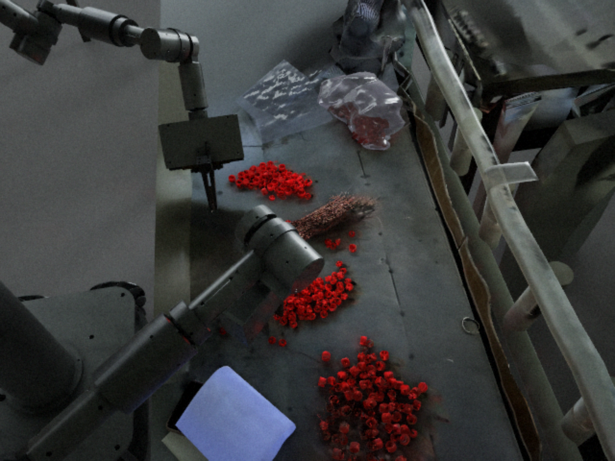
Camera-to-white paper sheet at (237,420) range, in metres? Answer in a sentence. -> In camera coordinates, the white paper sheet at (237,420) has a depth of 0.81 m.
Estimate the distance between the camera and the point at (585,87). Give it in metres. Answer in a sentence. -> The point at (585,87) has a depth from the camera of 1.61 m.
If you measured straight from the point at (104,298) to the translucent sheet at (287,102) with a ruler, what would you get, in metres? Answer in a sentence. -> As the crow flies, the point at (104,298) to the translucent sheet at (287,102) is 0.75 m.
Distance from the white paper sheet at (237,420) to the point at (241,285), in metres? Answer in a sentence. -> The real-world distance between the point at (241,285) and the white paper sheet at (237,420) is approximately 0.32 m.
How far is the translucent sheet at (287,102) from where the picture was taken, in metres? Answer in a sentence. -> The camera is separated from the translucent sheet at (287,102) by 1.31 m.
